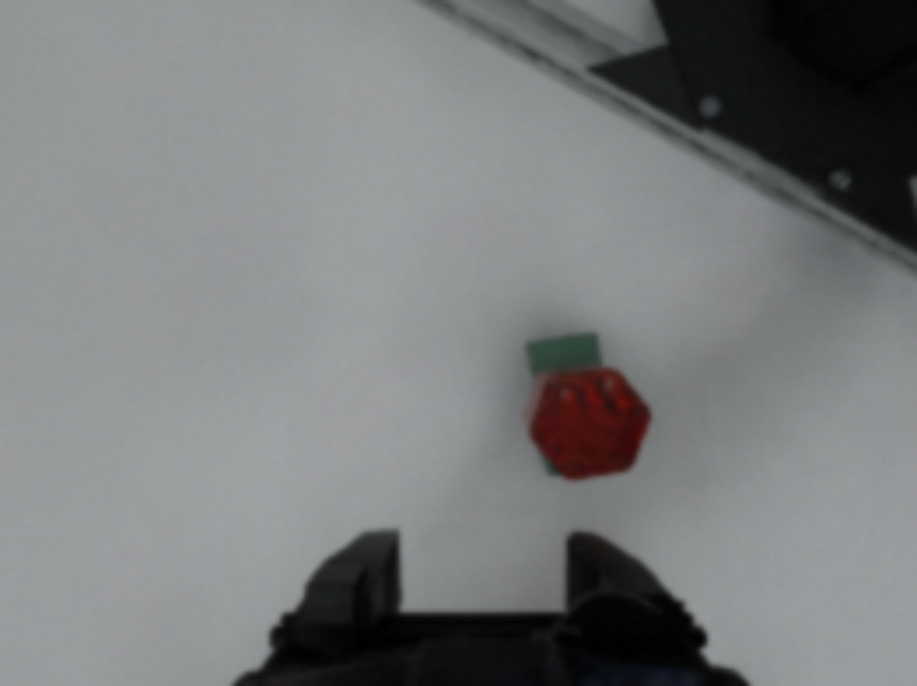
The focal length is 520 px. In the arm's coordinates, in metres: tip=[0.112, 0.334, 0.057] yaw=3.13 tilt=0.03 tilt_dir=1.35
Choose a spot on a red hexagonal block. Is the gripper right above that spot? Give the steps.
Red hexagonal block: at (561, 407)
Where the gripper would land: (482, 485)
Error right in the image ~ 0.027 m
Error up in the image ~ 0.048 m
Image right, in the arm's axes = (cos(yaw), sin(yaw)) = (cos(3.13), sin(3.13)) = (-1.000, 0.012)
Image up, in the arm's axes = (-sin(yaw), cos(yaw)) = (-0.012, -1.000)
Move = error right * image right + error up * image up = 0.027 * (-1.000, 0.012) + 0.048 * (-0.012, -1.000) = (-0.028, -0.048) m
Target = tip + move = (0.112, 0.334) + (-0.028, -0.048) = (0.084, 0.286) m
Distance to move = sqrt((-0.028)**2 + (-0.048)**2) = 0.056 m
Lined up (within 0.02 m)? 0.056 >= 0.02, so no
